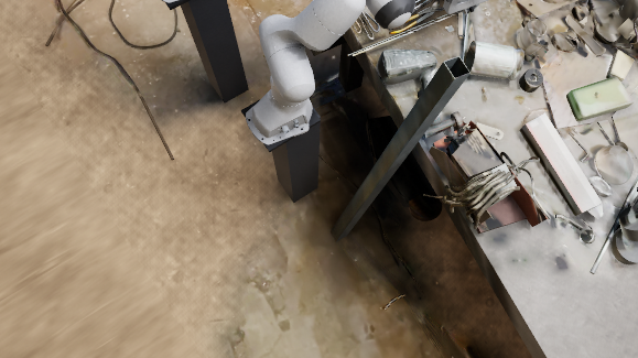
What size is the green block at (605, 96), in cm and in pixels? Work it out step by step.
Actual size ≈ 21.2 cm
Opposite edges: (570, 107), (626, 90)
Apparent size = √((626 - 570)² + (107 - 90)²) = 59 px
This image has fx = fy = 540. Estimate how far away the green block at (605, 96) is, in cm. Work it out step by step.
Distance = focal length · actual size / apparent size = 540 · 21.2 / 59 = 194.0 cm
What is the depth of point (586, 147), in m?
1.87
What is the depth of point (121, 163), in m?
2.57
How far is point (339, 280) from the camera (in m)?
2.56
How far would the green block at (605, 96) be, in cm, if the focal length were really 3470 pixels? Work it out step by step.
Distance = focal length · actual size / apparent size = 3470 · 21.2 / 59 = 1246.8 cm
